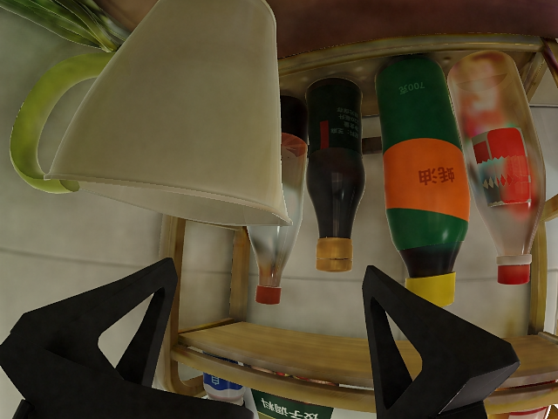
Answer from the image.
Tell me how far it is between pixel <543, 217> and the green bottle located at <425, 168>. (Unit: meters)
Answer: 0.168 meters
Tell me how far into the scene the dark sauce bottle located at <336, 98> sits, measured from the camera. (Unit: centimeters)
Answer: 25.8 centimeters
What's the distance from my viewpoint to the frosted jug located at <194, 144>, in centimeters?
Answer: 10.3 centimeters
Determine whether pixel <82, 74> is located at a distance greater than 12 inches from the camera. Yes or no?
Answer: no
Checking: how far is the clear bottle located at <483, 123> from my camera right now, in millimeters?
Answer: 181 millimeters
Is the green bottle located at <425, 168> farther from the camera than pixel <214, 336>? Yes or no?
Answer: no
